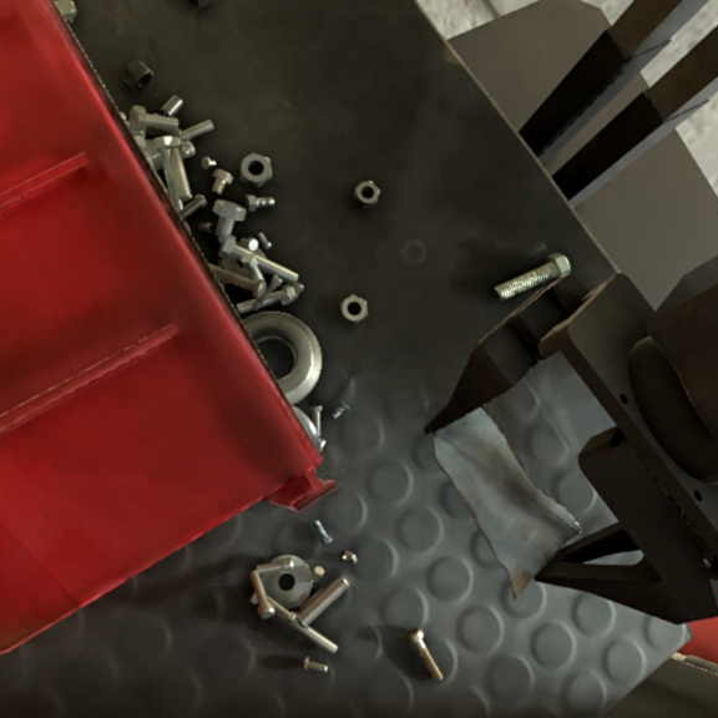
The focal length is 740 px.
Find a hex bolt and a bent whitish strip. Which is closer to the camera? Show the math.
Hex bolt: pixel (506, 289), depth ≈ 40.6 cm
Bent whitish strip: pixel (537, 535), depth ≈ 33.2 cm
Compare the depths: 33.2 < 40.6
Closer to the camera: bent whitish strip
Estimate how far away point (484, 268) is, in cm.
41.6
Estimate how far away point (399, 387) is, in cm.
39.5
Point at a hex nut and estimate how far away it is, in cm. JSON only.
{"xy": [267, 172], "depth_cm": 40.1}
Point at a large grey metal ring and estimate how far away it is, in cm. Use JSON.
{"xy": [261, 327], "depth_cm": 36.9}
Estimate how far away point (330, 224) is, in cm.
40.7
